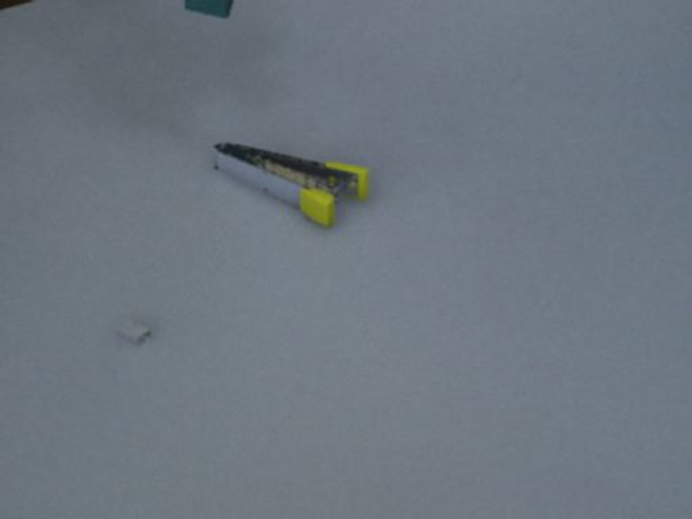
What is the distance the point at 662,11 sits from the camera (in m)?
0.960

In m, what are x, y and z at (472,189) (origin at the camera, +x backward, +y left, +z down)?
(-0.730, -0.071, -0.039)

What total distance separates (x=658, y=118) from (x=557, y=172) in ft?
0.341

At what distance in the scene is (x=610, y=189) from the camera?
73.6 cm

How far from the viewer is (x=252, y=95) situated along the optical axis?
821 millimetres

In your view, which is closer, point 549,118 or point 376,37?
point 549,118

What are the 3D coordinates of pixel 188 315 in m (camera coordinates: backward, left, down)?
(-0.621, 0.076, 0.027)

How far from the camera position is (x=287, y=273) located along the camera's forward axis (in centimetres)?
65.4

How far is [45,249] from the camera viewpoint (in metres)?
0.665

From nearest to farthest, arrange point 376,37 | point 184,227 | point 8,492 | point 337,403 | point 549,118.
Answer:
point 8,492
point 337,403
point 184,227
point 549,118
point 376,37

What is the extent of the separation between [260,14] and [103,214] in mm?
288

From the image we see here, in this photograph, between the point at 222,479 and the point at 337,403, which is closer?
the point at 222,479

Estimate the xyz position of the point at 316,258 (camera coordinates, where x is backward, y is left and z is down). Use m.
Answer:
(-0.666, 0.015, 0.000)

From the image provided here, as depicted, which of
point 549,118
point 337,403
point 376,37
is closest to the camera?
point 337,403

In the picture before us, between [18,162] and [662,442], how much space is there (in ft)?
1.296

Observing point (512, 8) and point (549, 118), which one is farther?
point (512, 8)

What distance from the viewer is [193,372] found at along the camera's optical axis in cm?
58.5

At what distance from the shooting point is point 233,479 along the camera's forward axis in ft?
1.731

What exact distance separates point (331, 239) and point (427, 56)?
24.4cm

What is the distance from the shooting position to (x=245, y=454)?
540 mm

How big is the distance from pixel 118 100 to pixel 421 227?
9.06 inches

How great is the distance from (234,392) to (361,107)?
0.290 m

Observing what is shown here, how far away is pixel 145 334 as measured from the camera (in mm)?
606
